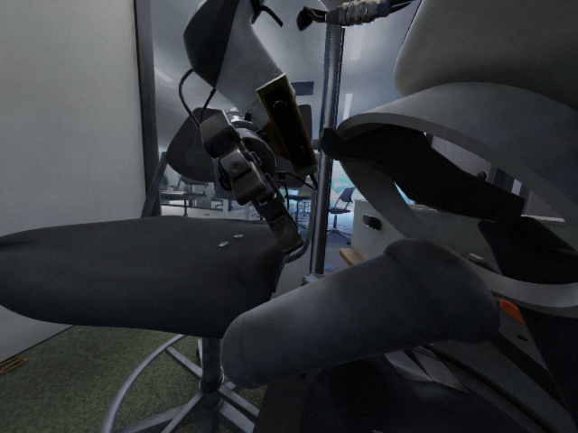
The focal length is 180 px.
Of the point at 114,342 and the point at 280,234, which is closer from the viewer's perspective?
the point at 280,234

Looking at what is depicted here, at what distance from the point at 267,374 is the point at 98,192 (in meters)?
1.572

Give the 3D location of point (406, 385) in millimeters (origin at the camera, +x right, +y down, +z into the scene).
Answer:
(66, 94, 98)

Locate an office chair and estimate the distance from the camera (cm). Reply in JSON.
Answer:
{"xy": [172, 293], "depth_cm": 19.0}

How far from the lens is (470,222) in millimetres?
288

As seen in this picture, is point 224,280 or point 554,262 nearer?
point 554,262

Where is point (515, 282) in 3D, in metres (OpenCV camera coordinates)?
(0.086, 0.025, 0.067)

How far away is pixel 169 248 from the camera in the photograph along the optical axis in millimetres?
320

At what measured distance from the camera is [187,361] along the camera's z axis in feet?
2.033

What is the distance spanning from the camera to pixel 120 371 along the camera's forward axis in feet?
2.633

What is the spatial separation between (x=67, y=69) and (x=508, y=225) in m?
1.713

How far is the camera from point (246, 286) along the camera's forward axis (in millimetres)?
193

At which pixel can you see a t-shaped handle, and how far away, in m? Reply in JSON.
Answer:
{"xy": [366, 314], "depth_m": 0.067}

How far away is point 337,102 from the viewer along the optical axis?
3.235 feet

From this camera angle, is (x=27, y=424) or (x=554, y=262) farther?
(x=27, y=424)

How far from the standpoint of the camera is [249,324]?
0.081 metres

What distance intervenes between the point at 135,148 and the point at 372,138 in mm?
1724

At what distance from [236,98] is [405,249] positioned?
1.042 feet

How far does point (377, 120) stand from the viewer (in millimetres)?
48
